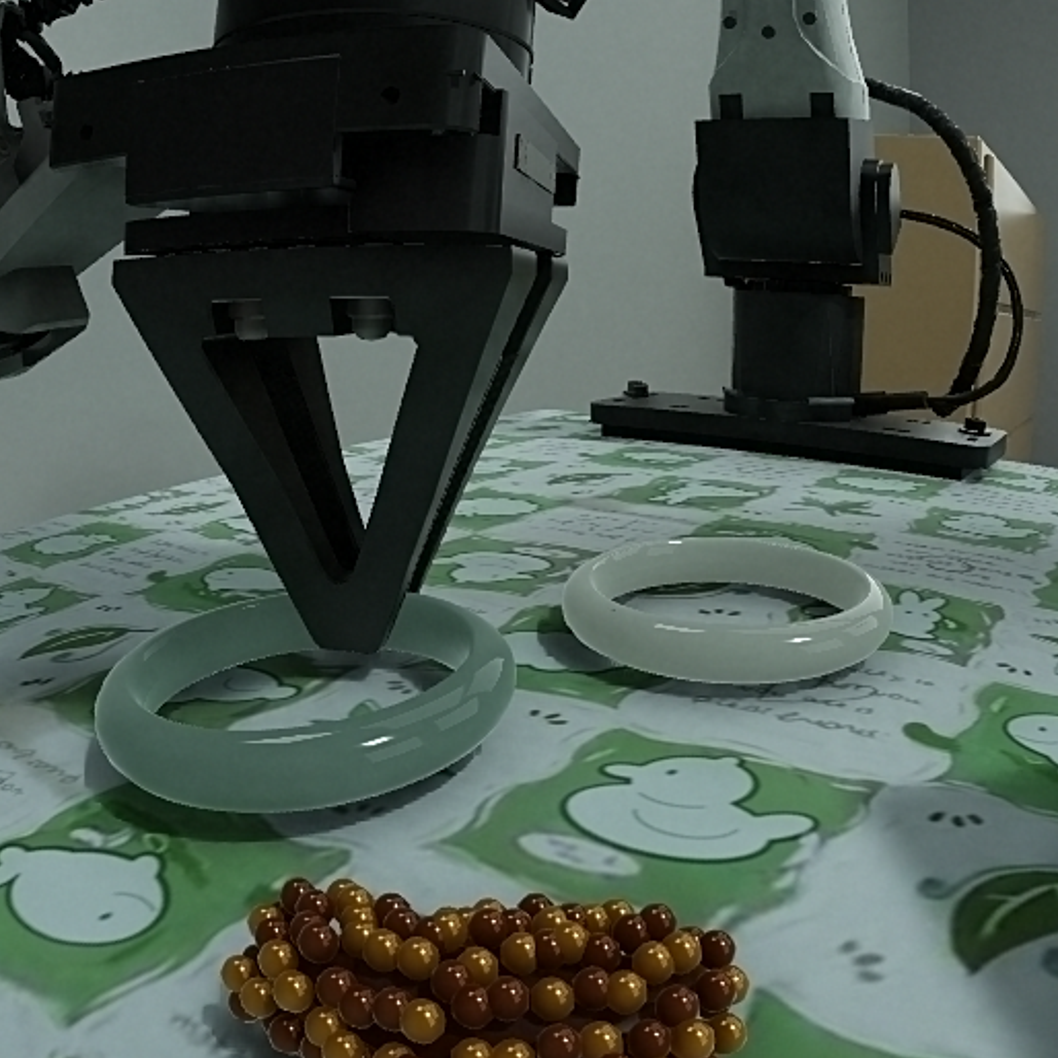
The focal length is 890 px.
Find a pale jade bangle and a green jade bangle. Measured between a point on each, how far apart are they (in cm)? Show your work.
Pale jade bangle: at (840, 583), depth ≈ 19.5 cm
Green jade bangle: at (488, 692), depth ≈ 13.1 cm
Offset across the image ≈ 7.1 cm
Depth offset = 19.5 − 13.1 = 6.4 cm
Total distance = √(offset across the image² + depth offset²) = √(7.1² + 6.4²) = 9.6 cm
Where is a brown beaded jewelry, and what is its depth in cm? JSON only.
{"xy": [390, 1009], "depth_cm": 6.9}
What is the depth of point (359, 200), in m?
0.10
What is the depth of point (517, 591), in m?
0.21
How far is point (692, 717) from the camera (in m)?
0.15
